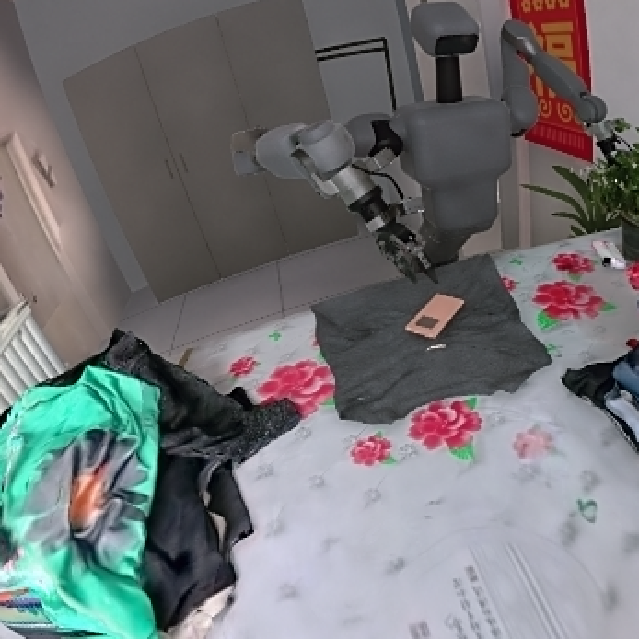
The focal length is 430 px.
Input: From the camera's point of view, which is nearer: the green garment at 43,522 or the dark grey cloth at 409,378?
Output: The green garment, by the look of it.
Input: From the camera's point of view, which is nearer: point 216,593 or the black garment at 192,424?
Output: Point 216,593, by the look of it.
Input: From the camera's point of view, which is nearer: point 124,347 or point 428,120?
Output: Point 124,347, by the look of it.
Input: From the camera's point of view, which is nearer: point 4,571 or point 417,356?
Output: Point 4,571, by the look of it.
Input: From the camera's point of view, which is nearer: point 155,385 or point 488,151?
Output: Point 155,385, by the look of it.
